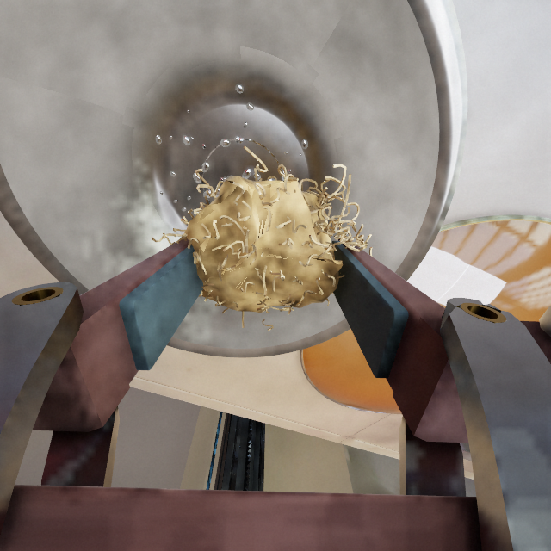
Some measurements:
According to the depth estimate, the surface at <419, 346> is 4 centimeters from the camera.
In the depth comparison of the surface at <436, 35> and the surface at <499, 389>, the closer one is the surface at <499, 389>.
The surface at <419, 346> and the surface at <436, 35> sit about 10 centimeters from each other.
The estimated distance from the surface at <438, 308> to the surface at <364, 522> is 4 centimeters.
